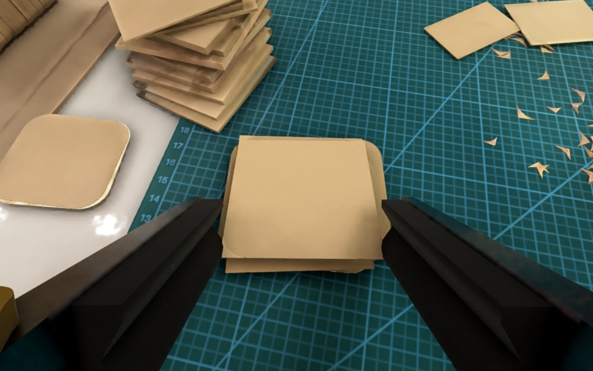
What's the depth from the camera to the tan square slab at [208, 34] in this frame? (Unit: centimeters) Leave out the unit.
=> 14.8
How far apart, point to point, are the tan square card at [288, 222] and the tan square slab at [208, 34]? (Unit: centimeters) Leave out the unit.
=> 9.9
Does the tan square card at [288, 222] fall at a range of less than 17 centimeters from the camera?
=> yes
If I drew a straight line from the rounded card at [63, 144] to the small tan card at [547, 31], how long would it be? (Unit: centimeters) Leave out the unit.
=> 28.9
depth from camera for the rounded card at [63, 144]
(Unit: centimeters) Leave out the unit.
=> 15.8
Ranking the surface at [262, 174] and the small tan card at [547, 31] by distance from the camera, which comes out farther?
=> small tan card at [547, 31]
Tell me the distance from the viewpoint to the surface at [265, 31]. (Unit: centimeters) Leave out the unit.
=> 18.1
